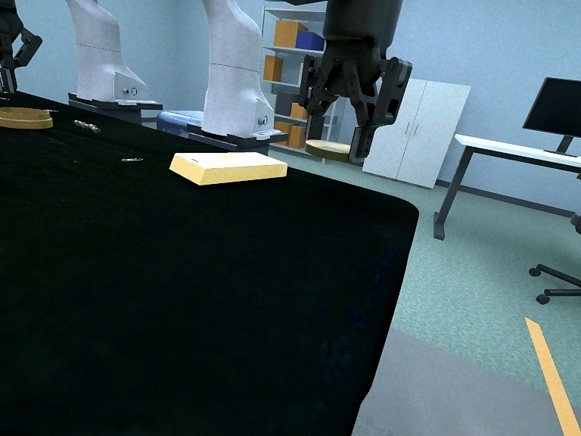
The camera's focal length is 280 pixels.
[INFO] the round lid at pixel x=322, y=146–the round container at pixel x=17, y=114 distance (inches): 20
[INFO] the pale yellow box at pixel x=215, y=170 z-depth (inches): 14
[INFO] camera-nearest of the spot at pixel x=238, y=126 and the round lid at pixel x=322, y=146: round lid at pixel x=322, y=146
